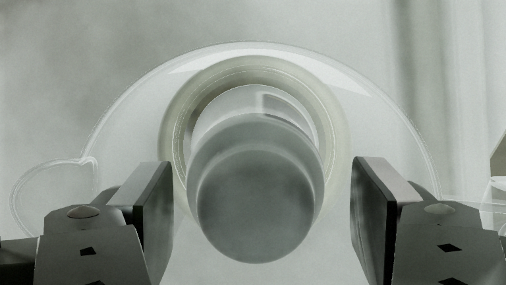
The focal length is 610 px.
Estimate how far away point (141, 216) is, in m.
0.11
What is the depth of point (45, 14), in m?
0.21
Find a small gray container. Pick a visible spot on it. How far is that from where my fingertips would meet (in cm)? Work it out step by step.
Where the fingertips would meet: at (261, 192), depth ~ 14.6 cm
Small gray container: at (232, 142), depth ~ 15.2 cm
Ahead = object depth - fingertip depth = 15.2 - 14.6 = 0.6 cm
Right of the fingertips ~ -0.7 cm
Down from the fingertips ~ -1.2 cm
Straight-line distance = sqrt(ahead**2 + right**2 + down**2) = sqrt(0.6**2 + (-0.7)**2 + (-1.2)**2) = 1.5 cm
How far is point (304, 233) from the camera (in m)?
0.14
